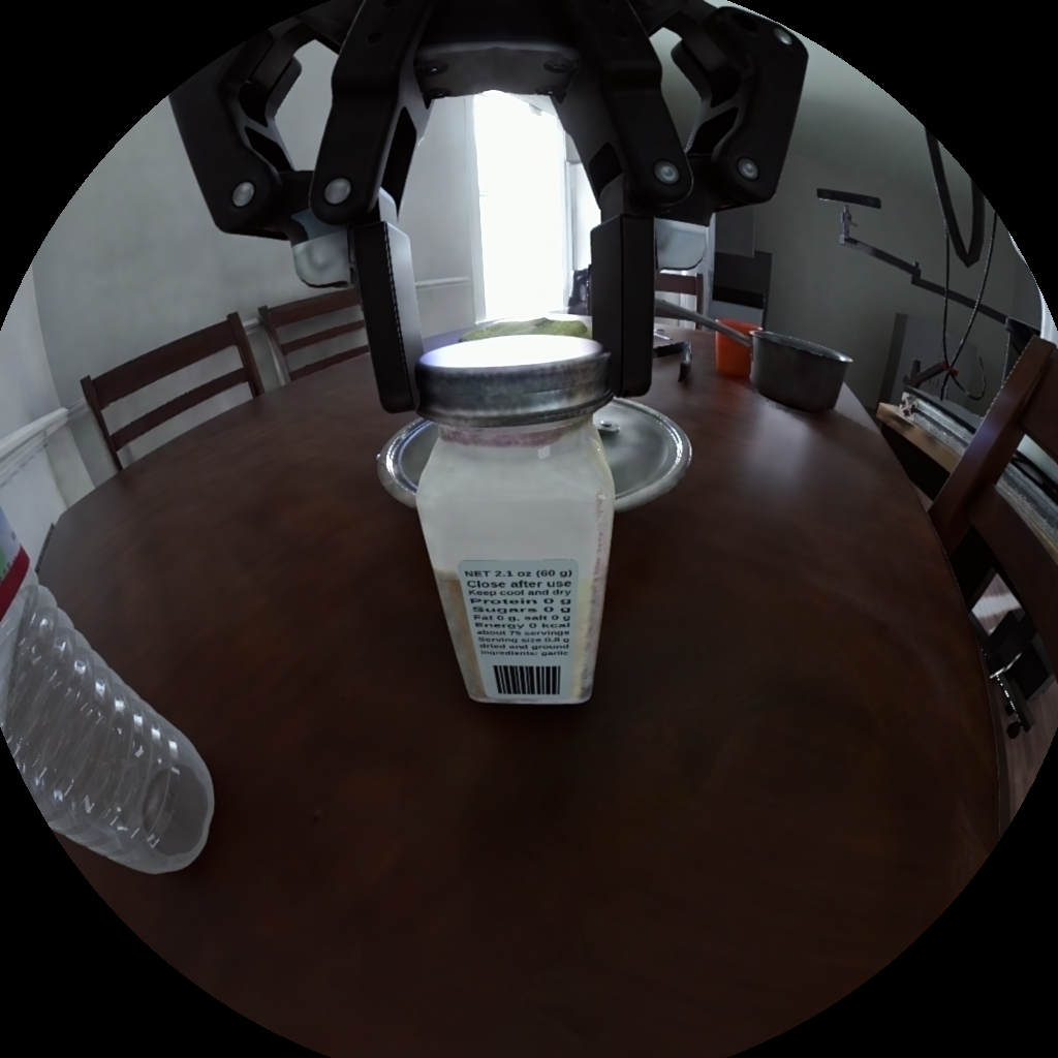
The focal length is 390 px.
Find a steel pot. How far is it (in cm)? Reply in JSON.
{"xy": [778, 358], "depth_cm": 38.1}
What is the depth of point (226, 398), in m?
0.933
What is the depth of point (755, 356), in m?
0.423
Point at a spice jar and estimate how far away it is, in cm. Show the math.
Position in the image: (500, 565)
Edge pixels: (433, 567), (609, 554)
Apparent size = sqrt((609 - 433)^2 + (567 - 554)^2) = 176 px
True size ≈ 4.0 cm
Distance = focal length * true size / apparent size = 390 * 4.0 / 176 = 8.9 cm
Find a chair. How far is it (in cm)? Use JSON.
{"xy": [226, 331], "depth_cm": 63.8}
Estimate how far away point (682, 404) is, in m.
0.396
